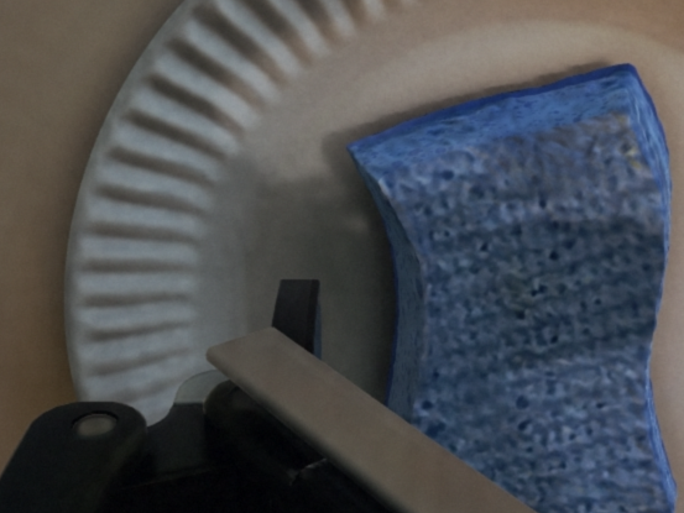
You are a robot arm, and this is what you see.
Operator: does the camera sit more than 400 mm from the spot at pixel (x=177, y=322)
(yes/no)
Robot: no
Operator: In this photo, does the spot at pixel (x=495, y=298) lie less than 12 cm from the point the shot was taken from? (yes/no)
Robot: no
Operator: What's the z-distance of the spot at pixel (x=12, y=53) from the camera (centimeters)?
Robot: about 22 cm
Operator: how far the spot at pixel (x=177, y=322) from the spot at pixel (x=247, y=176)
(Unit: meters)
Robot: about 0.04 m
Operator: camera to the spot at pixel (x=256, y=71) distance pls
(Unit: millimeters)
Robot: about 203 mm
